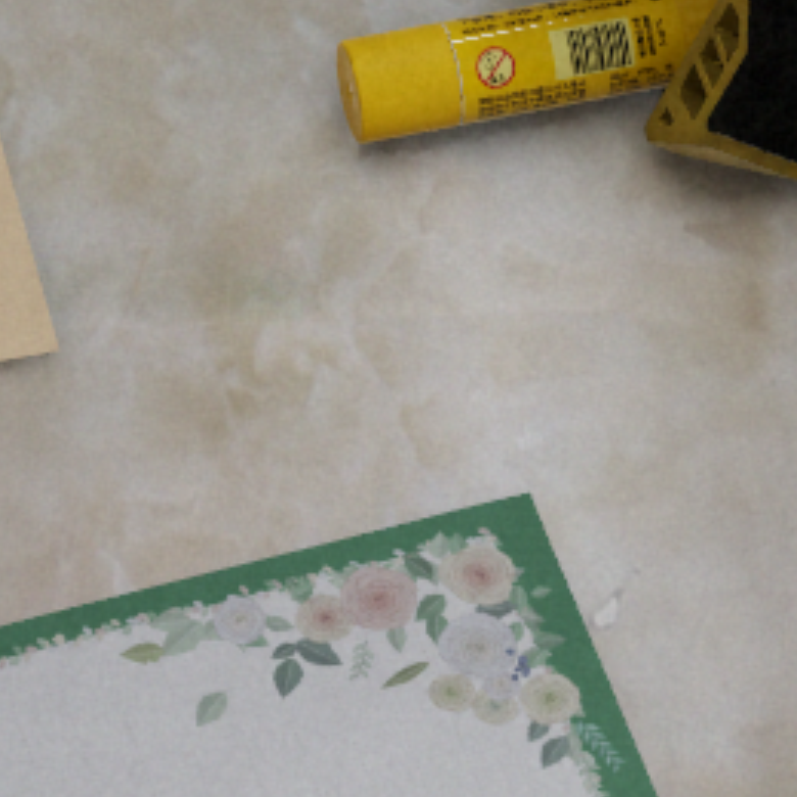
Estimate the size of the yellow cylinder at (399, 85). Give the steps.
Real size ≈ 2.5 cm
Endpoints: (389, 30), (408, 134)
Size in pixels = √((408 − 389)² + (134 − 30)²) = 106 px
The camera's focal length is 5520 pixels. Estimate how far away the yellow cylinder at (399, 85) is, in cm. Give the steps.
Depth = focal length × real size / size in pixels = 5520 × 2.5 / 106 = 130.2 cm
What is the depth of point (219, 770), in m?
1.231
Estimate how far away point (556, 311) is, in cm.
131.1
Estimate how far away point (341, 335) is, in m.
1.302
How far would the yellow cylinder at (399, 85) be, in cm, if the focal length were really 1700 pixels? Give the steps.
Depth = focal length × real size / size in pixels = 1700 × 2.5 / 106 = 40.1 cm
